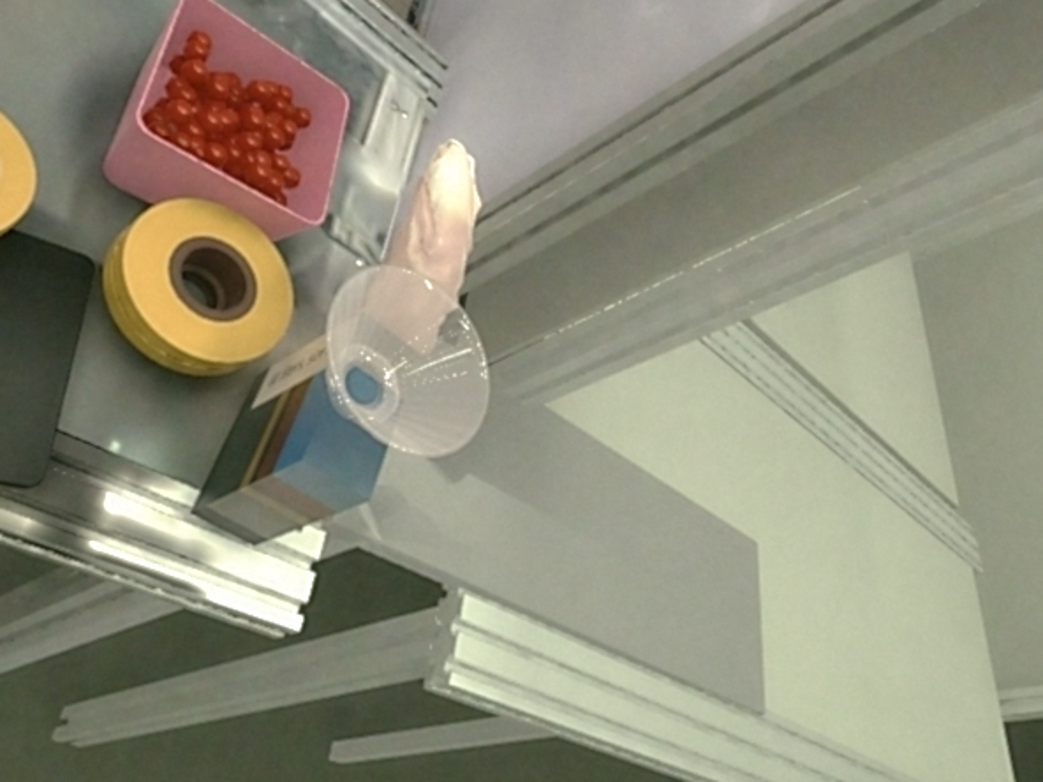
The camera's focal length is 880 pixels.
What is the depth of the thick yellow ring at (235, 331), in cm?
54.1
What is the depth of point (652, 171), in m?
0.606
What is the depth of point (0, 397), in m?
0.487
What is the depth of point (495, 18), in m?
0.925
